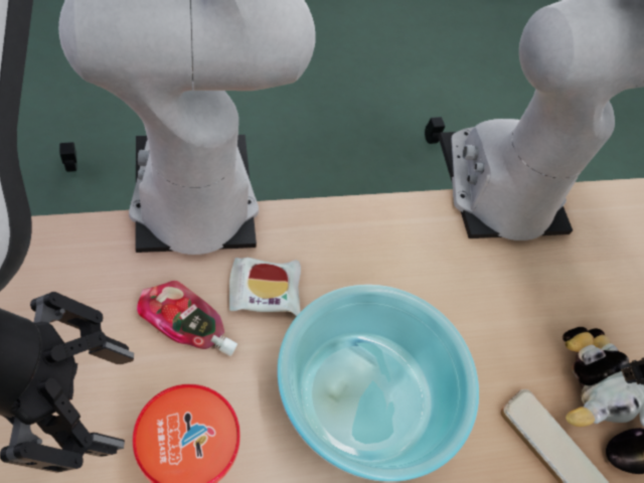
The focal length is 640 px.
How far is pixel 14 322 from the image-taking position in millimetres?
469

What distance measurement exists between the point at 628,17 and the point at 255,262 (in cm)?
53.4

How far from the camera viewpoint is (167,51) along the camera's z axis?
608 millimetres

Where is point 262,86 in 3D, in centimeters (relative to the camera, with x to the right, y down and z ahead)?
(-6.2, -16.2, 66.5)

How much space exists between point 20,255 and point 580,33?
0.599 metres

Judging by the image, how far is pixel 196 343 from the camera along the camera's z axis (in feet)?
2.738

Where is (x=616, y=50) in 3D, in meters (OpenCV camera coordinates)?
(0.313, -0.203, 0.697)

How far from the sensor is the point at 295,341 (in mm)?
779

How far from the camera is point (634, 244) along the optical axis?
3.444 ft

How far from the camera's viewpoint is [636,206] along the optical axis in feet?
3.582

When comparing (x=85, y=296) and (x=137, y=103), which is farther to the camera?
(x=85, y=296)

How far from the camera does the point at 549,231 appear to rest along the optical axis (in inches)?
40.12

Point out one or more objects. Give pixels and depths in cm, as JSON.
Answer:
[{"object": "light blue basin", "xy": [338, 375], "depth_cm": 85.0}, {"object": "white snack packet", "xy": [268, 286], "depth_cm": 88.1}, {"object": "flat case", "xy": [570, 457], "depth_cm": 82.7}, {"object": "pink pouch", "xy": [206, 325], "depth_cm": 82.8}]

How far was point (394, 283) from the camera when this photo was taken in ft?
3.088

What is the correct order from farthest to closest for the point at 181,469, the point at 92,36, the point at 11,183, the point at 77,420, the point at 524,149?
1. the point at 524,149
2. the point at 181,469
3. the point at 92,36
4. the point at 77,420
5. the point at 11,183

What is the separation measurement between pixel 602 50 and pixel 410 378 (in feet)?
1.504

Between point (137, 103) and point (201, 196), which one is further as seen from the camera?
point (201, 196)

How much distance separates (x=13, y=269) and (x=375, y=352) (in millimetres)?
595
